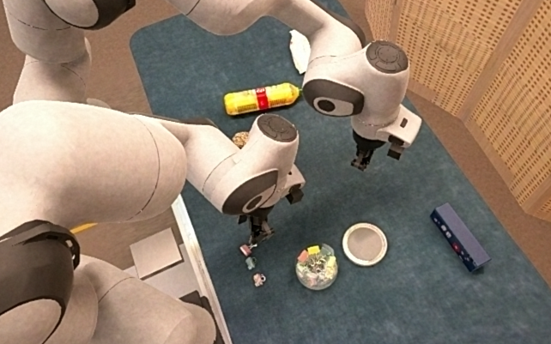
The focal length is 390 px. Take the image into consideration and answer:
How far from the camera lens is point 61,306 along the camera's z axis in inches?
11.15

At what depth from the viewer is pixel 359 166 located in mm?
819

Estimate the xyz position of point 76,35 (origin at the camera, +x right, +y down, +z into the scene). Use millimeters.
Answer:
(-331, -227, 689)

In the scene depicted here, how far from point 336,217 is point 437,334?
353mm

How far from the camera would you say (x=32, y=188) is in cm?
29.3

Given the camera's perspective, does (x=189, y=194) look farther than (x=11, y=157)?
Yes

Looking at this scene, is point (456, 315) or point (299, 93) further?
point (299, 93)

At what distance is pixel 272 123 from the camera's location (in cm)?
63.0

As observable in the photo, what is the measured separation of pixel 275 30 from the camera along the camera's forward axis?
4.347 ft

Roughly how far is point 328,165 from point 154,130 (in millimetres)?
712

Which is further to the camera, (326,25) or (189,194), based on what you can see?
(189,194)

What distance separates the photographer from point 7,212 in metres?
0.277

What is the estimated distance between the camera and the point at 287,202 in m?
1.016

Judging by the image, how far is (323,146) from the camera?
1089mm

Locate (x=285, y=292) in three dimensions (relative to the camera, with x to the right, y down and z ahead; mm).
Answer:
(24, 283, 905)

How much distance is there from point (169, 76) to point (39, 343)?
1090 mm

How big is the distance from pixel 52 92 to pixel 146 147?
0.496m
